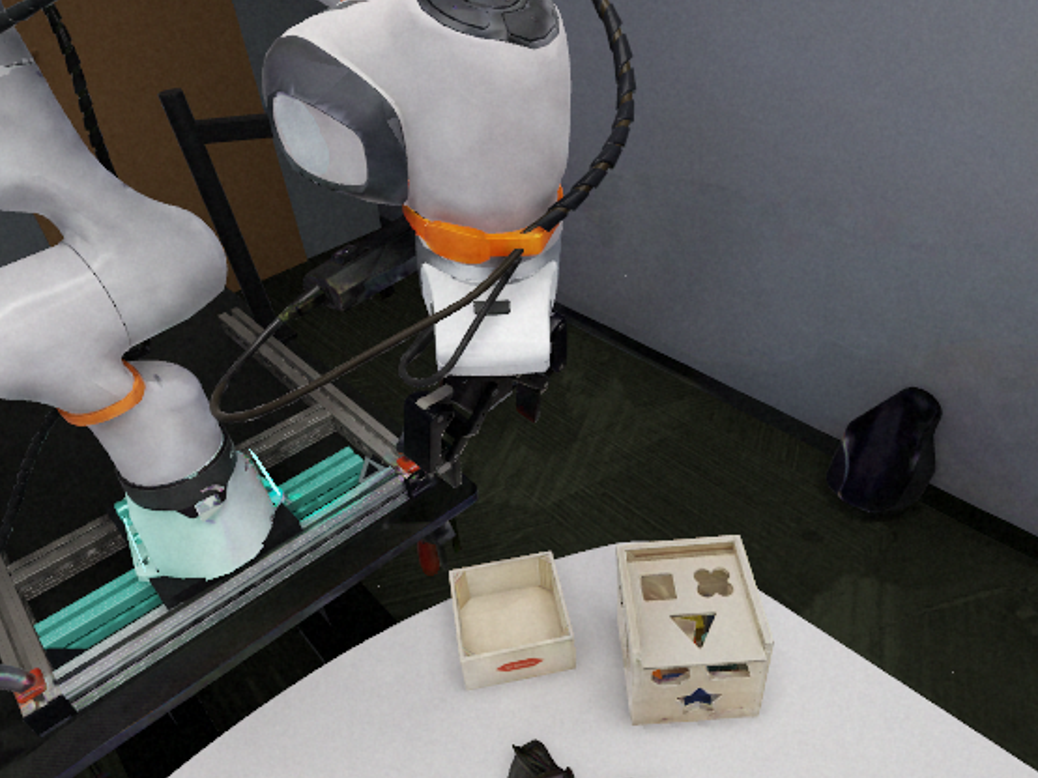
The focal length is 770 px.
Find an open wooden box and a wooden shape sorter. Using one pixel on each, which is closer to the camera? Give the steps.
Open wooden box: pixel (507, 599), depth ~ 99.3 cm
Wooden shape sorter: pixel (702, 565), depth ~ 85.2 cm
Compare the depths: 85.2 < 99.3
Closer: wooden shape sorter
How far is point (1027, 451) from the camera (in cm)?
175.1
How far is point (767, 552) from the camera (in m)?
1.948
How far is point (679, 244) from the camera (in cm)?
225.1
